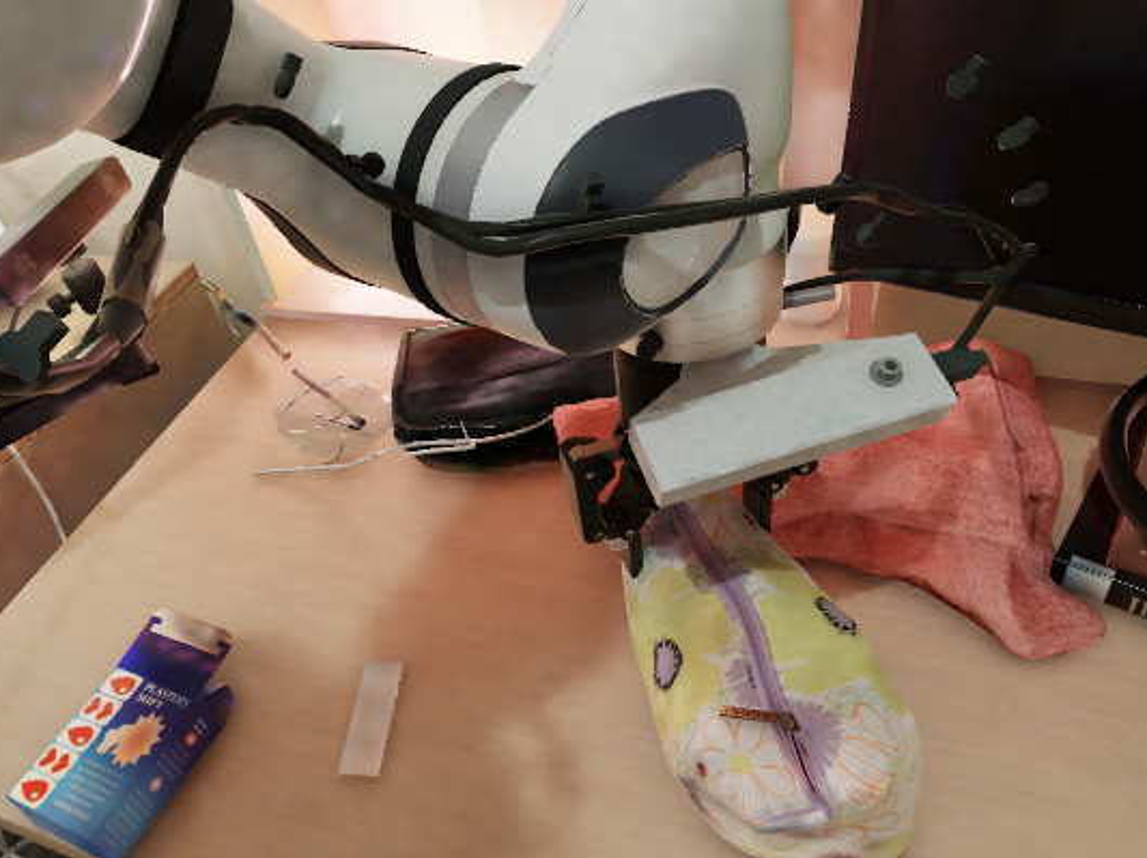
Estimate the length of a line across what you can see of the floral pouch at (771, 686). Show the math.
Physical span ≈ 12.1 cm
Endpoints: (665, 752), (860, 632)
Span in pixels = sqrt((860 - 665)^2 + (752 - 632)^2) = 229 px
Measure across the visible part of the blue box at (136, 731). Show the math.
Physical span ≈ 8.7 cm
Endpoints: (92, 696), (188, 773)
Span in pixels = sqrt((188 - 92)^2 + (773 - 696)^2) = 123 px
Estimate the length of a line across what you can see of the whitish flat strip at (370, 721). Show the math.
Physical span ≈ 8.2 cm
Endpoints: (357, 776), (386, 662)
Span in pixels = sqrt((386 - 357)^2 + (776 - 662)^2) = 118 px
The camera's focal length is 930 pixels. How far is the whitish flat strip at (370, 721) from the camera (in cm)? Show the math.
Distance = focal length * physical span / span in pixels = 930 * 8.2 / 118 = 64.6 cm
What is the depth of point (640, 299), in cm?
31.7
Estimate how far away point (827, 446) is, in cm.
38.7
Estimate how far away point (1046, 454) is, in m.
0.62
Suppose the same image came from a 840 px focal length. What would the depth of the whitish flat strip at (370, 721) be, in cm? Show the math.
Distance = focal length * physical span / span in pixels = 840 * 8.2 / 118 = 58.4 cm
